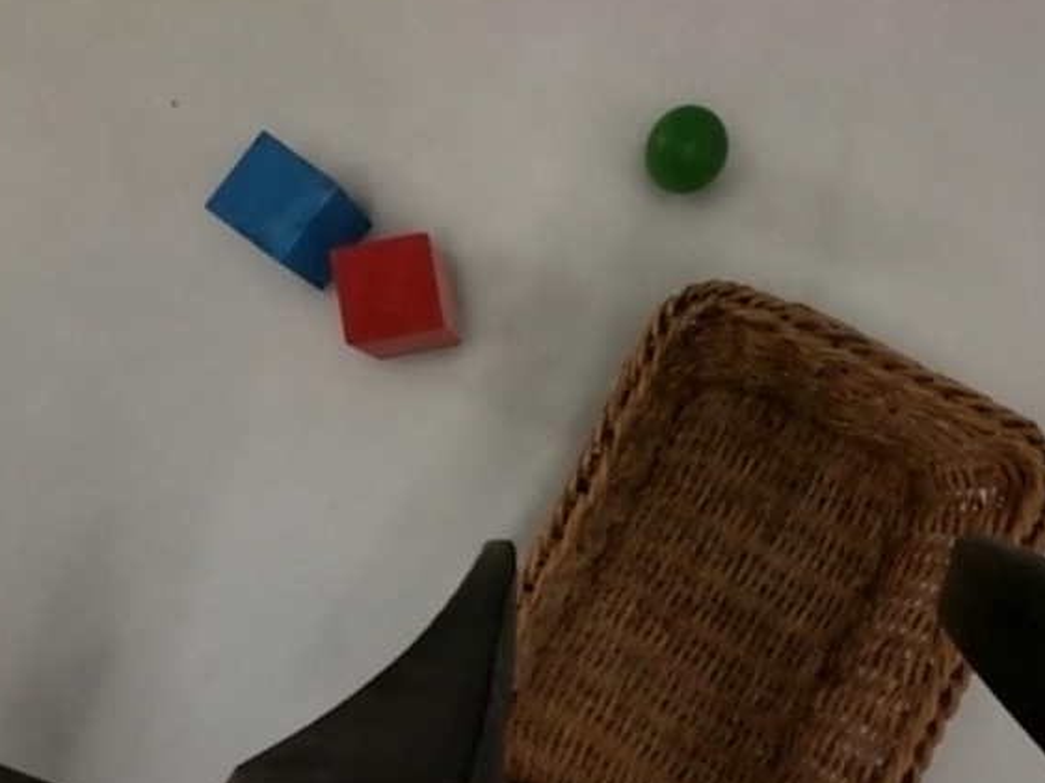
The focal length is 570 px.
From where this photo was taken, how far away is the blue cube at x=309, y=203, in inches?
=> Along the camera's viewing axis, the blue cube at x=309, y=203 is 11.2 inches out.
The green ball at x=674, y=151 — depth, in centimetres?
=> The estimated depth of the green ball at x=674, y=151 from the camera is 28.8 centimetres.
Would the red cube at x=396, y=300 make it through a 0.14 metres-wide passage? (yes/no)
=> yes
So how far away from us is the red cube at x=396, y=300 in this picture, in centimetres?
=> The red cube at x=396, y=300 has a depth from the camera of 27.8 centimetres.
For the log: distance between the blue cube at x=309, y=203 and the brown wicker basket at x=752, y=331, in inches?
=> The estimated distance from the brown wicker basket at x=752, y=331 to the blue cube at x=309, y=203 is 8.8 inches.
